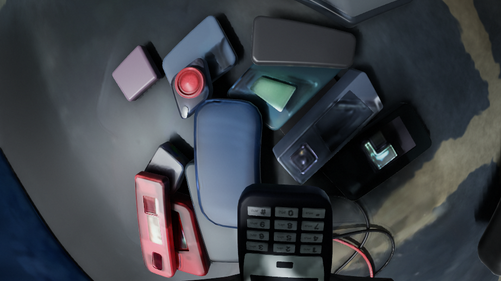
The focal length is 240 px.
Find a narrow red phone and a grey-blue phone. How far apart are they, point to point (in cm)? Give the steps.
Narrow red phone: pixel (157, 256), depth ≈ 21.1 cm
Grey-blue phone: pixel (310, 133), depth ≈ 18.7 cm
Difference across the image ≈ 19.7 cm
Depth difference = 21.1 - 18.7 = 2.4 cm
Distance = √(difference across the image² + depth difference²) = √(19.7² + 2.4²) = 19.8 cm
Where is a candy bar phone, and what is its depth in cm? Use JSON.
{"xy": [302, 241], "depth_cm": 12.3}
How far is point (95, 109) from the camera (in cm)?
20.7
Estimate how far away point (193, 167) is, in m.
0.204
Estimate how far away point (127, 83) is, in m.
0.189
